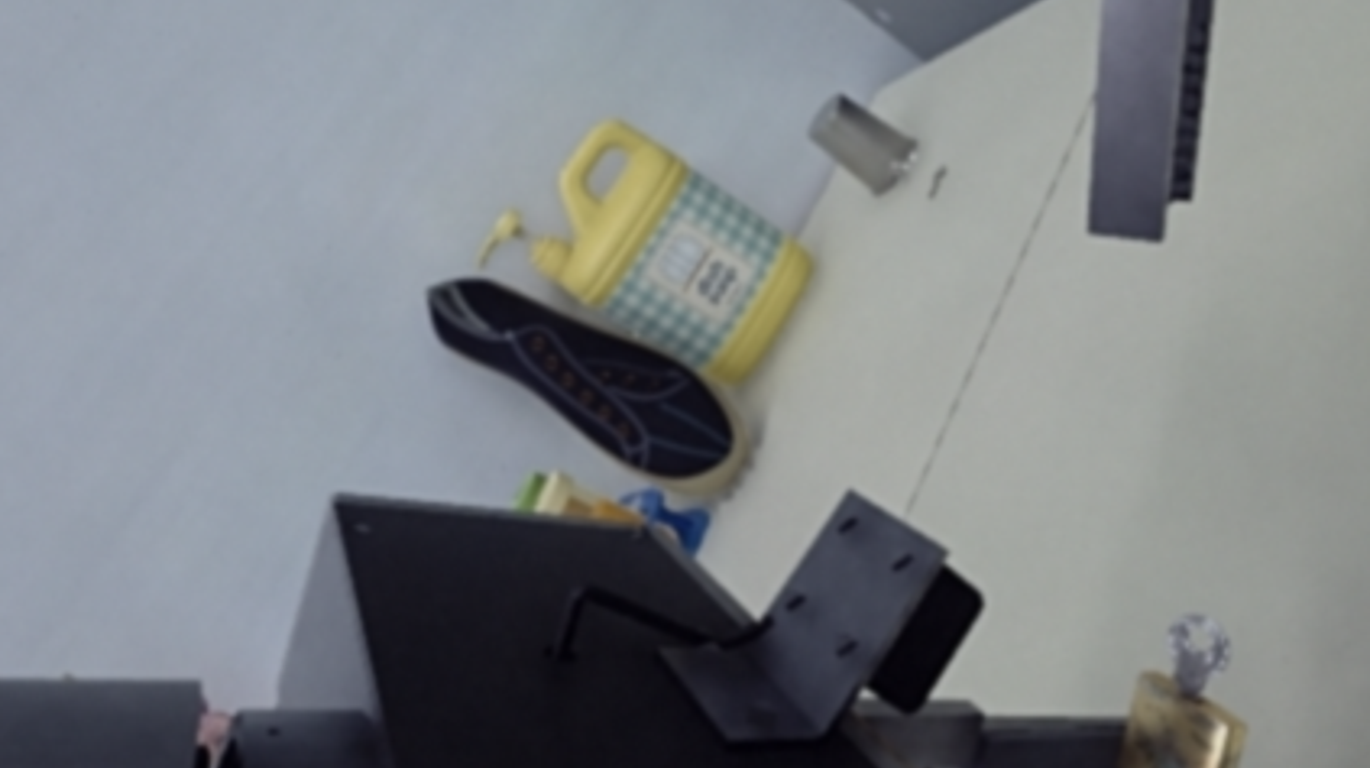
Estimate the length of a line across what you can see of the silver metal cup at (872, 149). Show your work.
Actual size ≈ 9.1 cm
Edges: (819, 107), (903, 174)
Apparent size = √((903 − 819)² + (174 − 107)²) = 107 px
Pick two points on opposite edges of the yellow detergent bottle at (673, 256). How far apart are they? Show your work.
Actual size ≈ 22.3 cm
Edges: (560, 185), (783, 324)
Apparent size = √((783 − 560)² + (324 − 185)²) = 263 px
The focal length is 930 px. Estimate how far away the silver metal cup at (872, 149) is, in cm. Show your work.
Distance from the camera = focal length × actual size ÷ apparent size = 930 × 9.1 ÷ 107 = 79.1 cm
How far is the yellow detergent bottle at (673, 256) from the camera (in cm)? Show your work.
Distance from the camera = focal length × actual size ÷ apparent size = 930 × 22.3 ÷ 263 = 78.9 cm
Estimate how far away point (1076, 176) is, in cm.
54.5
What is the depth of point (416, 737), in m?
0.12
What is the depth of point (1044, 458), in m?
0.43
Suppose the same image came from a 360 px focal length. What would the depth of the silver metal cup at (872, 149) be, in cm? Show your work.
Distance from the camera = focal length × actual size ÷ apparent size = 360 × 9.1 ÷ 107 = 30.6 cm
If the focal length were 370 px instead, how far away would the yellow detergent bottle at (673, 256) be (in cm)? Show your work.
Distance from the camera = focal length × actual size ÷ apparent size = 370 × 22.3 ÷ 263 = 31.4 cm
